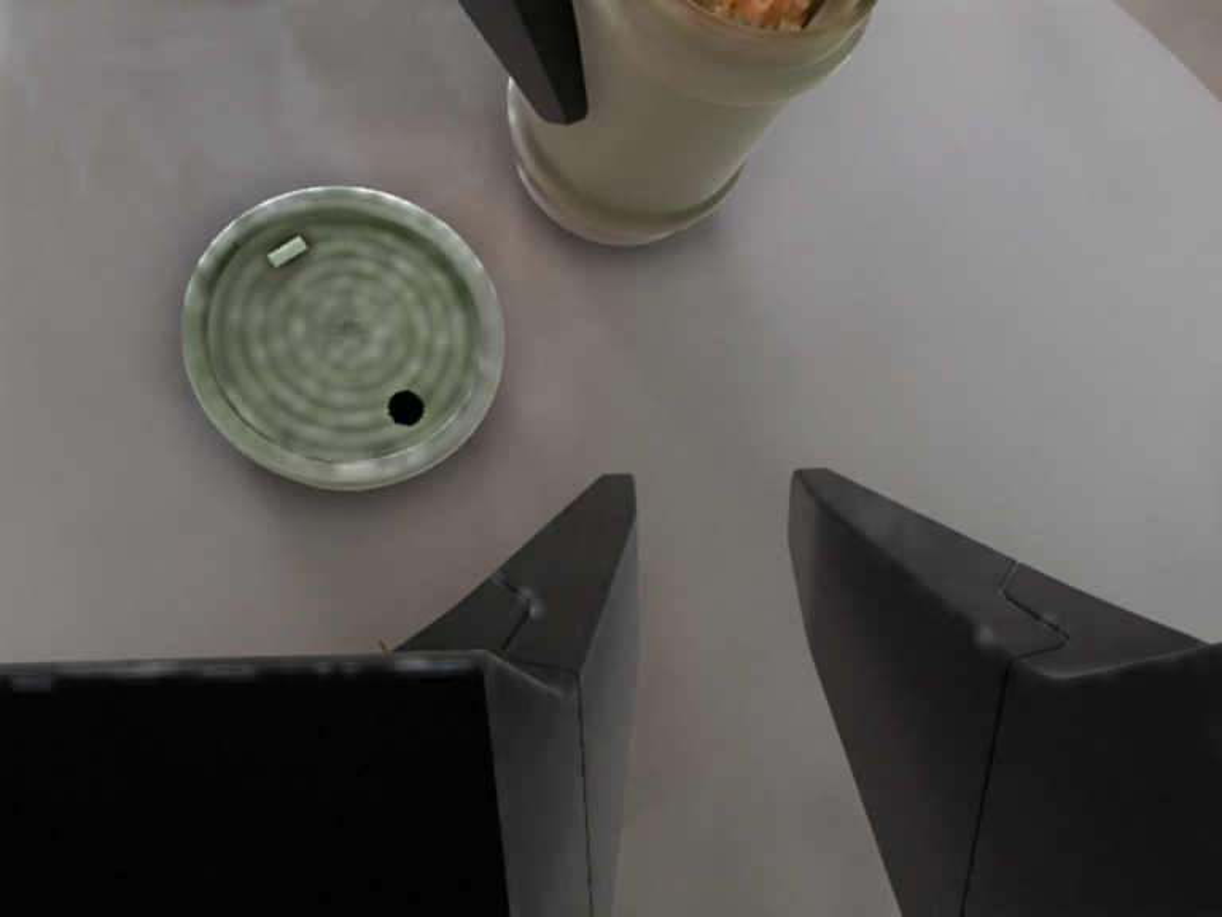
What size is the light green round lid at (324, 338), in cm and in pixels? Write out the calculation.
Physical span ≈ 5.0 cm
Endpoints: (181, 338), (504, 338)
Apparent span = 504 − 181 = 323 px
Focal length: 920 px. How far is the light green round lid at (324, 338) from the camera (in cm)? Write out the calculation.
Depth = focal length × physical span / apparent span = 920 × 5.0 / 323 = 14.2 cm
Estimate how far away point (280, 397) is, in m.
0.145
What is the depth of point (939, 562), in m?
0.077
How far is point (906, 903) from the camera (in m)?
0.081
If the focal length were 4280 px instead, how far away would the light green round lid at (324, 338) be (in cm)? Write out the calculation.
Depth = focal length × physical span / apparent span = 4280 × 5.0 / 323 = 66.3 cm
